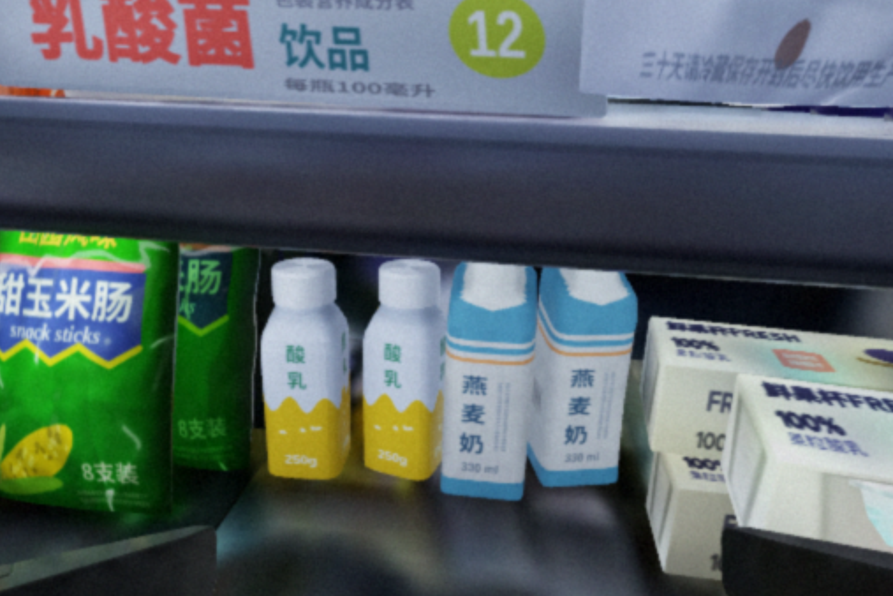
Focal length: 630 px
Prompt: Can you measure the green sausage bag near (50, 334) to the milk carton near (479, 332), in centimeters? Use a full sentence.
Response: Measured point to point, the green sausage bag near (50, 334) and the milk carton near (479, 332) are 22.9 cm apart.

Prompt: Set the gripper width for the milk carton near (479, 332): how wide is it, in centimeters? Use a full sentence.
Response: The width across the milk carton near (479, 332) works out to 5.0 cm.

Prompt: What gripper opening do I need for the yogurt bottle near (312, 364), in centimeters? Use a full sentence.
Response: From the image, the width of the yogurt bottle near (312, 364) is estimated at 5.3 cm.

